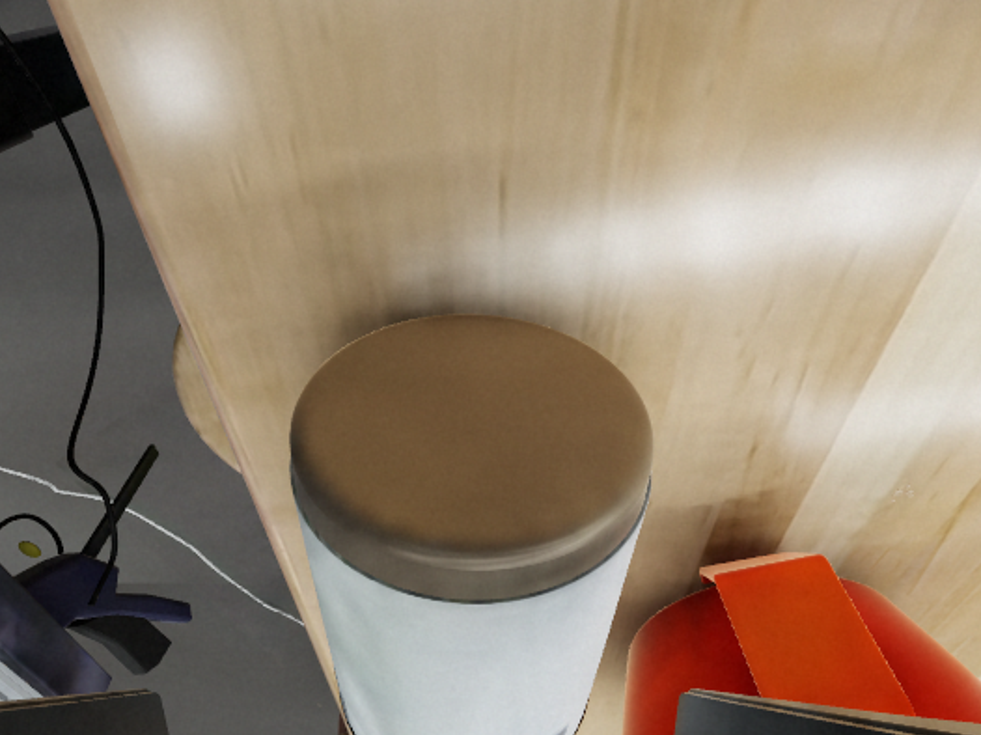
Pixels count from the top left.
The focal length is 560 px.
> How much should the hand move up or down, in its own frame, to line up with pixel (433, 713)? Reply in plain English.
The gripper's vertical error to pixel (433, 713), expressed in its own frame, is 21 mm down.
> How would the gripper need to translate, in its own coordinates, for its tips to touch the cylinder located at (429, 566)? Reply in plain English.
It needs 1 mm right, 22 mm up and 5 mm forward.
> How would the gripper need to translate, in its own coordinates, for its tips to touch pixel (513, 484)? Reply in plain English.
It needs 14 mm right, 30 mm up and 17 mm forward.
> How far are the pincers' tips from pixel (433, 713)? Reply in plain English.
30 mm away.
